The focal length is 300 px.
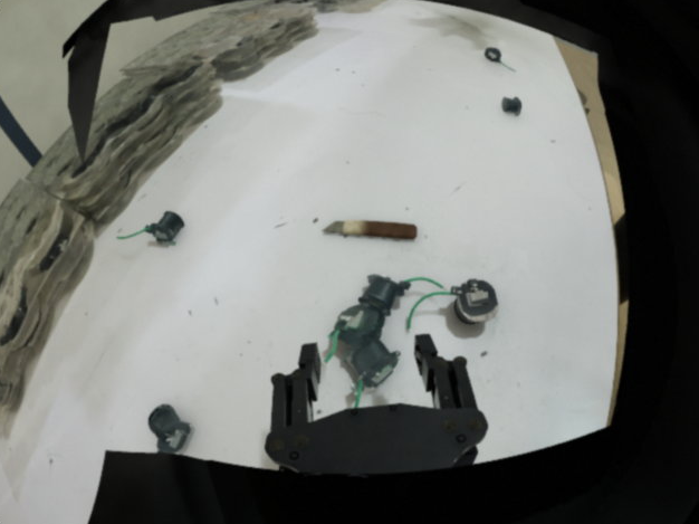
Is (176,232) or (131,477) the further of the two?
(176,232)

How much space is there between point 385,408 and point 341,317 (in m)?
0.127

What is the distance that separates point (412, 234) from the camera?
0.987ft

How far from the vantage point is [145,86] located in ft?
1.750

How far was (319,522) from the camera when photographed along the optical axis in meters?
0.014

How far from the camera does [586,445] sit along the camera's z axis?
0.013 metres

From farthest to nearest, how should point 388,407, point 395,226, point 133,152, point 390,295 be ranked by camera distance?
point 133,152 → point 395,226 → point 390,295 → point 388,407

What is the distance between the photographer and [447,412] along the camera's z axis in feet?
0.361

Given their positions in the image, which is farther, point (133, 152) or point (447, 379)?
point (133, 152)

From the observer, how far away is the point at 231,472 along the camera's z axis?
0.048 feet

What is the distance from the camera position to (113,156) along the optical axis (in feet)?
1.215

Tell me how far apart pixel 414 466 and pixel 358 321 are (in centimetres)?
14.8

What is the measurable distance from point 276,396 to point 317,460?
4.3 centimetres

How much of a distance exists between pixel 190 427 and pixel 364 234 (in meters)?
0.252

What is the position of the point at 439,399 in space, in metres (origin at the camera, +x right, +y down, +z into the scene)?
(0.040, 0.061, 0.122)

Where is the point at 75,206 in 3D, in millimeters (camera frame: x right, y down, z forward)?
(-427, -88, 331)

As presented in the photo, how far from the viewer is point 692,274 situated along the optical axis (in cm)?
0.8
